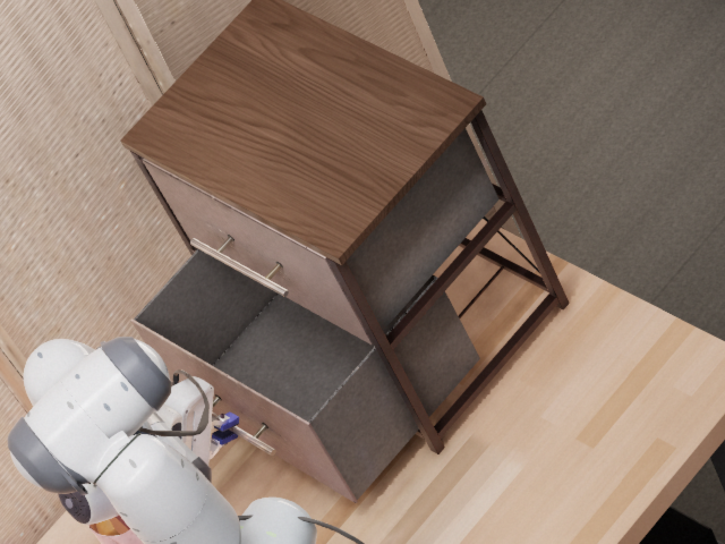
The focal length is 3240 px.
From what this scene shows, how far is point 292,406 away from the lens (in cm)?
465.2

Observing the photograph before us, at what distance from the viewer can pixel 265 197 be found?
4.32m

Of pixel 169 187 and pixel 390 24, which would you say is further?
pixel 390 24

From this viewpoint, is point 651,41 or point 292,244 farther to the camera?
point 651,41

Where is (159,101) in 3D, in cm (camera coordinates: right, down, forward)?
(-28.2, -23.6, 449.2)

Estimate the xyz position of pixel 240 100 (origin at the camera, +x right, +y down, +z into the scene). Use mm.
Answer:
(-167, -235, 4443)

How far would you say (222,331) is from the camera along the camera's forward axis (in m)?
4.73

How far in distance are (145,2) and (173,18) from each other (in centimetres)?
6.1

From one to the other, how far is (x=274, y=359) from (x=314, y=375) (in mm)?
75

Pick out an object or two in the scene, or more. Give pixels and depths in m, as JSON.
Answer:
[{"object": "brown drawer cabinet", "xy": [298, 229], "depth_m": 4.267}]

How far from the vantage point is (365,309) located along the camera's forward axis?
4.32m

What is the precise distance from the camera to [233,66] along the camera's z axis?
4487 millimetres

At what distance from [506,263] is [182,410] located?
0.57 meters

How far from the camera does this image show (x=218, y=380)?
450.4 cm

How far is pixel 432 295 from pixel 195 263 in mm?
395

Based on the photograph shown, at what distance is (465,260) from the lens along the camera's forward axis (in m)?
4.44

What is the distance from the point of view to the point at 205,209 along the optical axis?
4438 mm

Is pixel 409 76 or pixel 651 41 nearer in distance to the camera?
pixel 409 76
